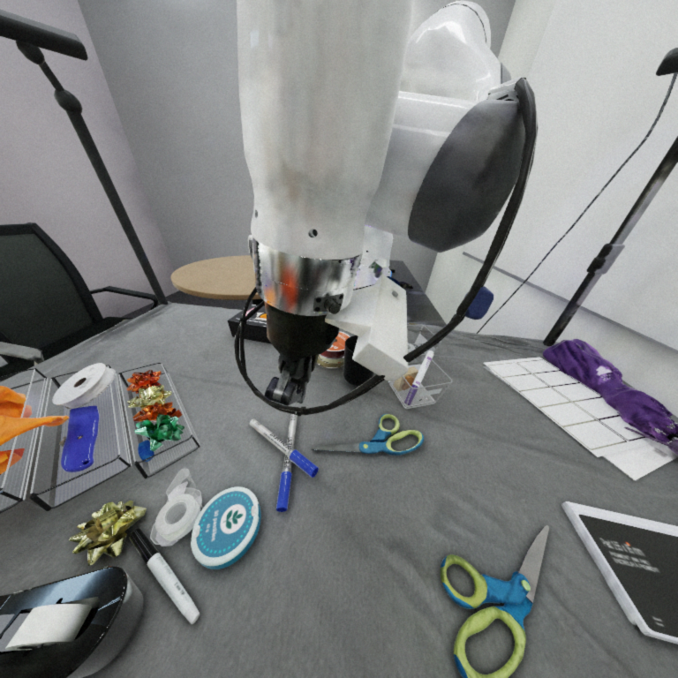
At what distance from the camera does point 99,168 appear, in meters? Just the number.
0.560
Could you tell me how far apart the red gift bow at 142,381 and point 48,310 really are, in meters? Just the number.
1.116
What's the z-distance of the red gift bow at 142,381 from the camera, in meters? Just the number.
0.430
